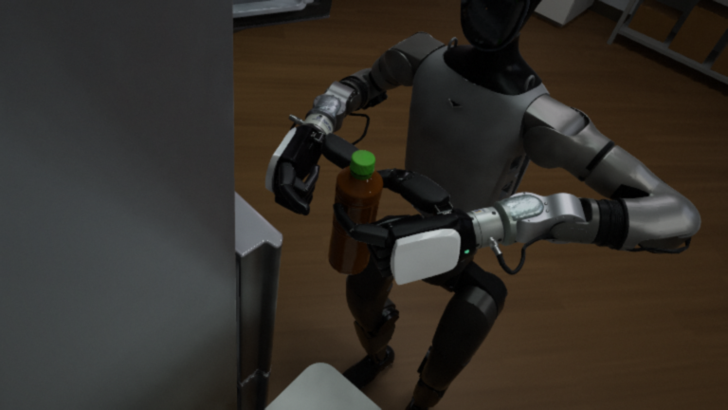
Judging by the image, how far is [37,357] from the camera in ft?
1.493

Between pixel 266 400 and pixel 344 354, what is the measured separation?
0.713 meters

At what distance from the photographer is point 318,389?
829mm

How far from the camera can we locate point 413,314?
1840 mm

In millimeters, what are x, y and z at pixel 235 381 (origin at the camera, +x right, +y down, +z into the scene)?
(-208, 285, 863)

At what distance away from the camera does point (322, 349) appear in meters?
1.690

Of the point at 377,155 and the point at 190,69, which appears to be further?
the point at 377,155

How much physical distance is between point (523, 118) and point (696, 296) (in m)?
1.817

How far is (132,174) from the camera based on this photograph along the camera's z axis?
1.375ft

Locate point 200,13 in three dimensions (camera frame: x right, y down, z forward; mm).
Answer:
(-117, -137, 382)

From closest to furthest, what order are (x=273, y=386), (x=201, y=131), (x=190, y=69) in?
(x=190, y=69) < (x=201, y=131) < (x=273, y=386)

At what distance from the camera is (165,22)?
36.2cm

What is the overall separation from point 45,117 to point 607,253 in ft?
7.368

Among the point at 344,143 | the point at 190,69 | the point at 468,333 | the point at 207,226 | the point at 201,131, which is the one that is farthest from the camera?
the point at 468,333

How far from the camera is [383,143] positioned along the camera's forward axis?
8.064 ft

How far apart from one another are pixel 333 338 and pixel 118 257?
132.4cm

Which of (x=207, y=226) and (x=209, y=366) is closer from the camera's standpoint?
(x=207, y=226)

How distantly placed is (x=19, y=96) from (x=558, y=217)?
0.581 meters

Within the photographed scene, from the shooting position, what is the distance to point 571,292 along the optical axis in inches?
79.87

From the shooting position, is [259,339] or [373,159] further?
[259,339]

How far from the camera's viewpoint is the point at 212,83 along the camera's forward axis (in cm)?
43.2

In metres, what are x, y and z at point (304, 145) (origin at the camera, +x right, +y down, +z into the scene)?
(-0.088, -0.088, 0.793)

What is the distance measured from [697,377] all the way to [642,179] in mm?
1542
